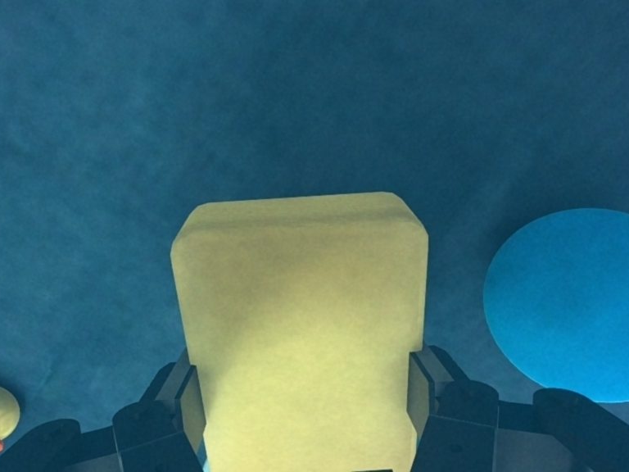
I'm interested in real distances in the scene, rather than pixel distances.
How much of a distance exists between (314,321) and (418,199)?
7.4 cm

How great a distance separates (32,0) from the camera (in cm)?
14.6

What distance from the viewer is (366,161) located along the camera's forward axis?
16.7 centimetres

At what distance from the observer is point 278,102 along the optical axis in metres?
0.16

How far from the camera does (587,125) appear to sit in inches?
6.21

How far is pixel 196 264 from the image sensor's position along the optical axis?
0.12 metres

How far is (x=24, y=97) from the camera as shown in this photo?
0.16m

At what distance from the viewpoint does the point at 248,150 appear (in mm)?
167

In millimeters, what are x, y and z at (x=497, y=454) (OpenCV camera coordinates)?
(41, 49, 100)

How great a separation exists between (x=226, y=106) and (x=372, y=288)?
87 mm

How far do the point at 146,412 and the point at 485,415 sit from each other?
2.99 inches

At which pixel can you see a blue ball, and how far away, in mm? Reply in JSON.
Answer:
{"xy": [589, 278], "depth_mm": 127}

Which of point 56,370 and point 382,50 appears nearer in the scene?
point 382,50

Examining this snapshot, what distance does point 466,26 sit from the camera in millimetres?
145

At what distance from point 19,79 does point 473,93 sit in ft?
0.54

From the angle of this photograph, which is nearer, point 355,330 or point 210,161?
point 355,330

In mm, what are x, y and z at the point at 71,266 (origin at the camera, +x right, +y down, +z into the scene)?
(-112, 14, 197)

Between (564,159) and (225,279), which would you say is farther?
(564,159)
